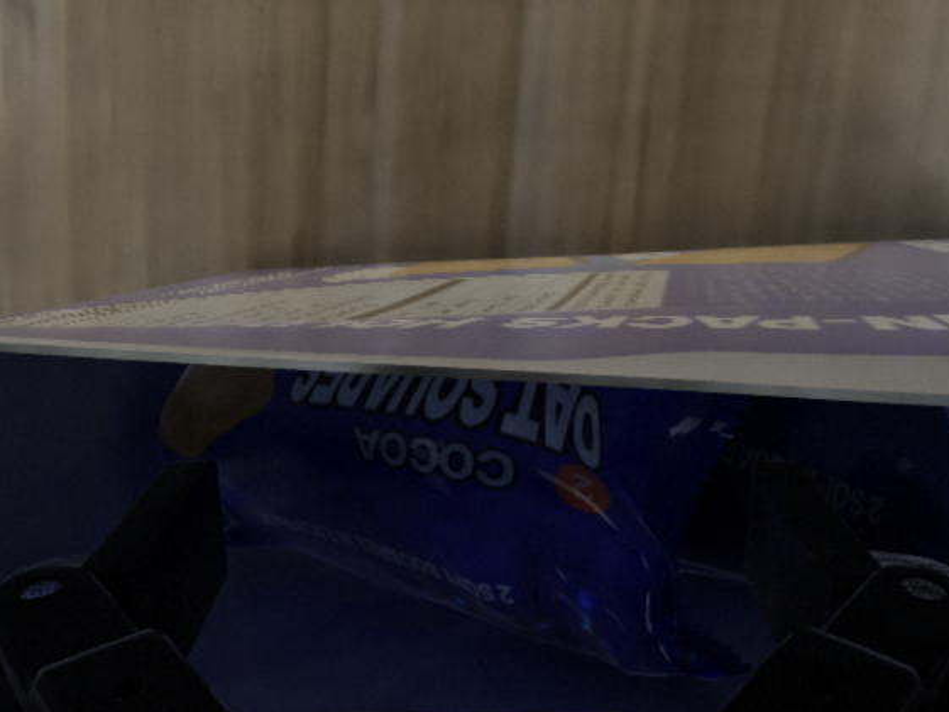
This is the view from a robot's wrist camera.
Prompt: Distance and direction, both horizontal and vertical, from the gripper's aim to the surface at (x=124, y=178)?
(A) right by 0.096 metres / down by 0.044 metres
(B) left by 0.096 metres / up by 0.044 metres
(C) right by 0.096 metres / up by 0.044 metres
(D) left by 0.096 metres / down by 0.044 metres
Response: B

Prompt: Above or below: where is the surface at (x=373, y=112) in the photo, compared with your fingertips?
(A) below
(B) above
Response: B

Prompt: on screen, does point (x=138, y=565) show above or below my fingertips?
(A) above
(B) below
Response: B

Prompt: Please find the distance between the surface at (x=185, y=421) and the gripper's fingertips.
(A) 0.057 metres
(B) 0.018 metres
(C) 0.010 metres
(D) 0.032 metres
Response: A

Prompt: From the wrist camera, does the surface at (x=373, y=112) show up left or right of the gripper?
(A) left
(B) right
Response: A

